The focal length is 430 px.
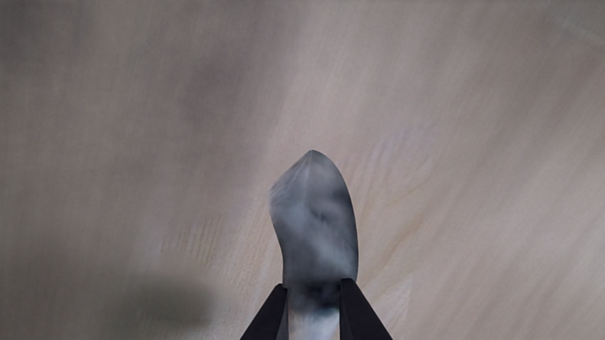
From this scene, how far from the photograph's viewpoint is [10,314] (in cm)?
18.5

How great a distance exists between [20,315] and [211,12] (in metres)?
0.155

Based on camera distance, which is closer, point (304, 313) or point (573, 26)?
point (304, 313)

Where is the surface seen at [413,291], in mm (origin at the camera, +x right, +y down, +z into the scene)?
(56, 61, 216)

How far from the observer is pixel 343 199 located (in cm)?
9.5

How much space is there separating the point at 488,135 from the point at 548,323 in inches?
5.41

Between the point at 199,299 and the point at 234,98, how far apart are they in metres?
0.098

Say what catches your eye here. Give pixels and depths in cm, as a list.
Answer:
- packet [315, 284]: 10.7 cm

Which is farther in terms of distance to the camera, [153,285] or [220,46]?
[153,285]

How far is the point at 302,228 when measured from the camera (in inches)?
3.89

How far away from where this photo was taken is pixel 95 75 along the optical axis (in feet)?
0.472

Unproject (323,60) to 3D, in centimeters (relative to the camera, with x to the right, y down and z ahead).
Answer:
(0.7, -3.9, 15.3)

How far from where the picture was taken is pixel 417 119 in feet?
0.557

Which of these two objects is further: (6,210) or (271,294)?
(6,210)

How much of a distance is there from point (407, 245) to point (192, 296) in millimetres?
102

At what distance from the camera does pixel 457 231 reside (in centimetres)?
20.1

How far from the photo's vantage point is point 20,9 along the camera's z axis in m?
0.131

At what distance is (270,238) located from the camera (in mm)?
187
